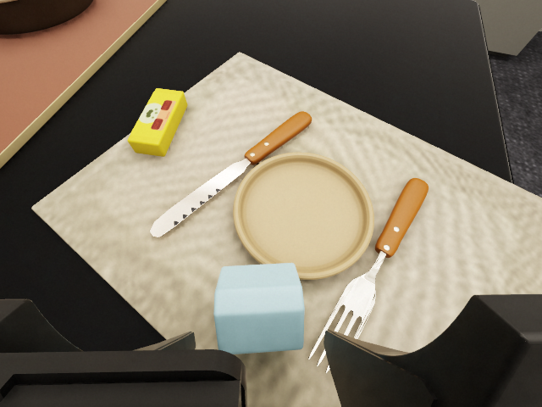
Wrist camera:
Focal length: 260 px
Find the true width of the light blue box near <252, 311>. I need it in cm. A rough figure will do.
roughly 5 cm
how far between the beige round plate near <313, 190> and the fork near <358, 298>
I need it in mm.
roughly 102 mm
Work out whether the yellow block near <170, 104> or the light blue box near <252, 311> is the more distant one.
the yellow block
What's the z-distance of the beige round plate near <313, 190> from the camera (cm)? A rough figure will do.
roughly 25 cm
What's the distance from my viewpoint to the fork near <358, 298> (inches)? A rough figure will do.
roughly 8 in
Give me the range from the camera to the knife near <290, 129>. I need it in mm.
roughly 275 mm
